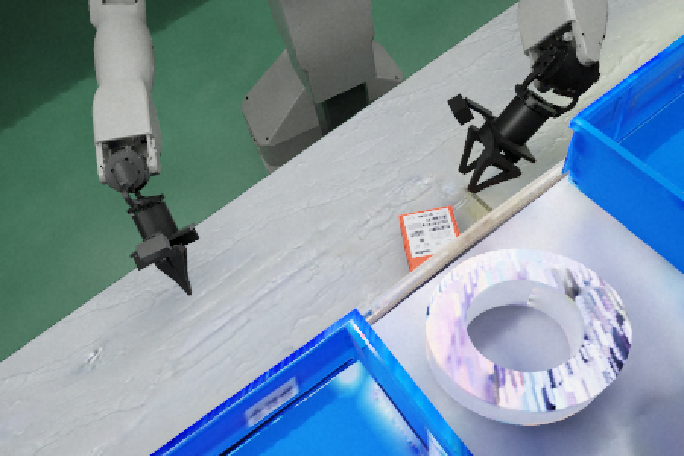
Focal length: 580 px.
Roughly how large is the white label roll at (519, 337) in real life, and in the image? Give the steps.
Actual size ≈ 15.3 cm
Edges: (425, 337), (630, 337)
Apparent size = 630 − 425 = 205 px
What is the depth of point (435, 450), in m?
0.45
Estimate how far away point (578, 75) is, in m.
0.79
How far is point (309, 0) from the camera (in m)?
1.14
